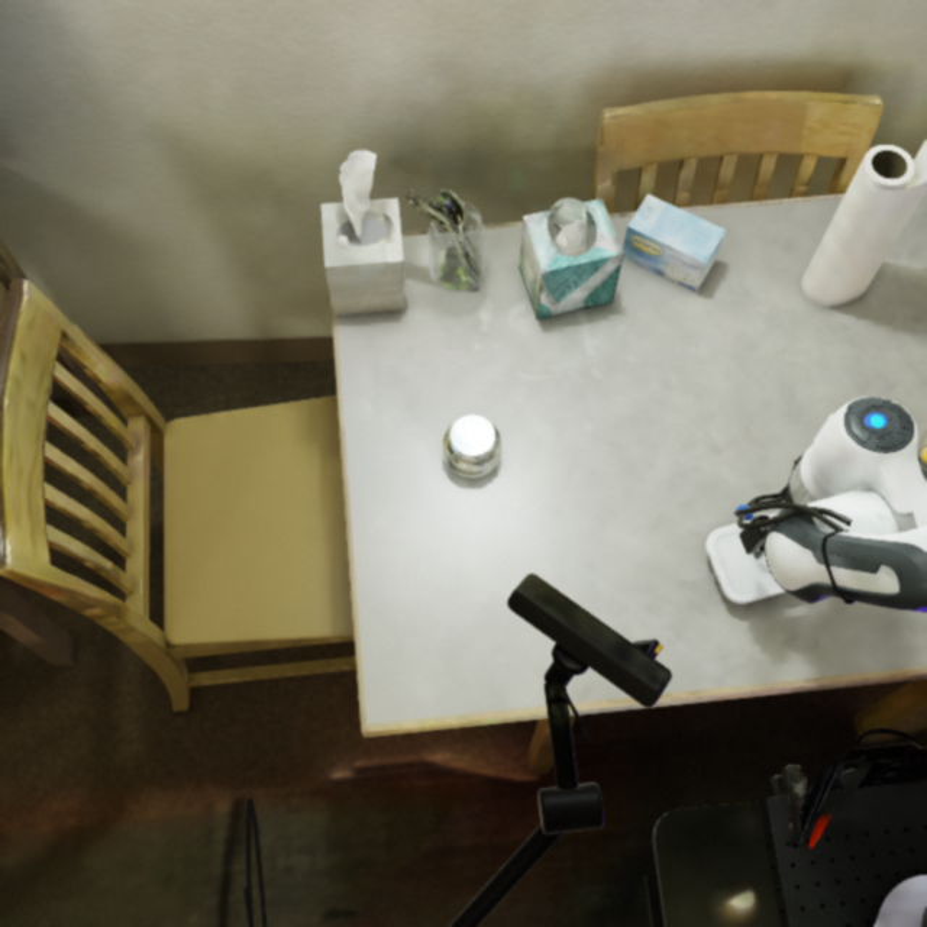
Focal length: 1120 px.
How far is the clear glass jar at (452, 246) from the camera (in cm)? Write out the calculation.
Physical span ≈ 8.0 cm
Endpoints: (428, 246), (485, 246)
Span in pixels = 485 - 428 = 57 px
Distance from the camera = focal length × physical span / span in pixels = 1120 × 8.0 / 57 = 157.2 cm
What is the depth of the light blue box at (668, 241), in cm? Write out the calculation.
Physical span ≈ 14.4 cm
Endpoints: (628, 223), (713, 262)
Span in pixels = √((713 - 628)² + (262 - 223)²) = 94 px
Distance from the camera = focal length × physical span / span in pixels = 1120 × 14.4 / 94 = 171.6 cm
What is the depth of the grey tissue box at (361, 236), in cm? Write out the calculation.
Physical span ≈ 24.0 cm
Endpoints: (354, 150), (368, 312)
Span in pixels = √((368 - 354)² + (312 - 150)²) = 163 px
Distance from the camera = focal length × physical span / span in pixels = 1120 × 24.0 / 163 = 164.9 cm
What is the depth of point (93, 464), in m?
2.396
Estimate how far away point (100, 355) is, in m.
1.709
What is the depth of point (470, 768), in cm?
214.5
